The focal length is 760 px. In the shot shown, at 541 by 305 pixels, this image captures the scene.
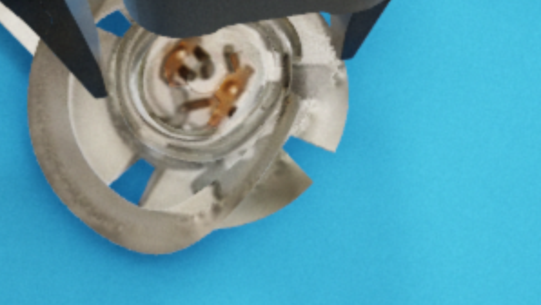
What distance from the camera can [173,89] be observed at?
255mm

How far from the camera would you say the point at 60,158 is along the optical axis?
24.4 cm

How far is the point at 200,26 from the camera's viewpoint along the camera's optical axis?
0.12 metres

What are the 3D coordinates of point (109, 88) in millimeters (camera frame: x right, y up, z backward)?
(-56, 22, -261)

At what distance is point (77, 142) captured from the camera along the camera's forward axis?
0.814 feet

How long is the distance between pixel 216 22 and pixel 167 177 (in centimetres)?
14.2

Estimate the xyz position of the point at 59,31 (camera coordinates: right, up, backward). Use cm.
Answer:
(-5.6, 3.2, -19.4)

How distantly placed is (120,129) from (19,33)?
49 mm

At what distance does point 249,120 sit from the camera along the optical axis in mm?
258

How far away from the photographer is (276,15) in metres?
0.12

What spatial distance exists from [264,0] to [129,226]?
0.456 ft

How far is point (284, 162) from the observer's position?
0.26 m

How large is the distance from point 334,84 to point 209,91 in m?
0.05

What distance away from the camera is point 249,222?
25.5cm

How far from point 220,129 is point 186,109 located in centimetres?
1.5

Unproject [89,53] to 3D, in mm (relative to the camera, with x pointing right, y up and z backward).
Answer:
(-50, 27, -205)

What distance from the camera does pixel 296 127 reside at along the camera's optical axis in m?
0.26
